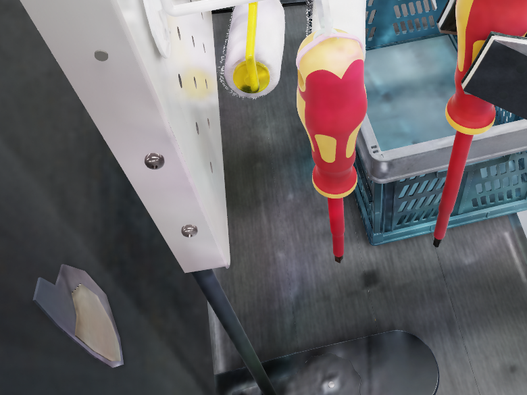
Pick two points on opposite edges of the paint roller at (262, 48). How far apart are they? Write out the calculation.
Actual size ≈ 4.1 cm
Edges: (227, 43), (283, 51)
Size in pixels = √((283 - 227)² + (51 - 43)²) = 57 px
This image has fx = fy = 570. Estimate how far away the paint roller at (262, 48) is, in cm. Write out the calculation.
Depth = focal length × actual size / size in pixels = 570 × 4.1 / 57 = 41.0 cm
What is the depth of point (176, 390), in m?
0.37
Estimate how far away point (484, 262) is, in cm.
59.0
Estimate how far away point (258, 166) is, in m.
0.66
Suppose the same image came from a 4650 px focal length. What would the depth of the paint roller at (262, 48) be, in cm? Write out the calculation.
Depth = focal length × actual size / size in pixels = 4650 × 4.1 / 57 = 334.5 cm
